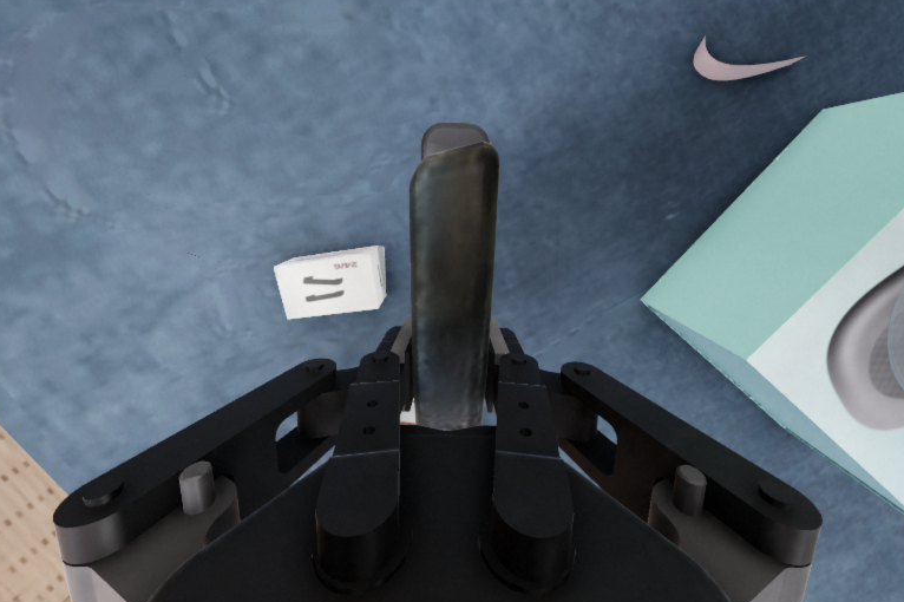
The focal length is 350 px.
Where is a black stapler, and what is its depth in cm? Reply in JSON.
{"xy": [452, 191], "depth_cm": 9.6}
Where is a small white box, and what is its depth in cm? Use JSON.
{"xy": [353, 290], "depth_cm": 22.2}
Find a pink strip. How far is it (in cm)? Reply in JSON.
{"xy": [705, 61], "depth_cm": 22.4}
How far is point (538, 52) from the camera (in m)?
0.226
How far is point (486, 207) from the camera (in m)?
0.098
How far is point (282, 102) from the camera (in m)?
0.228
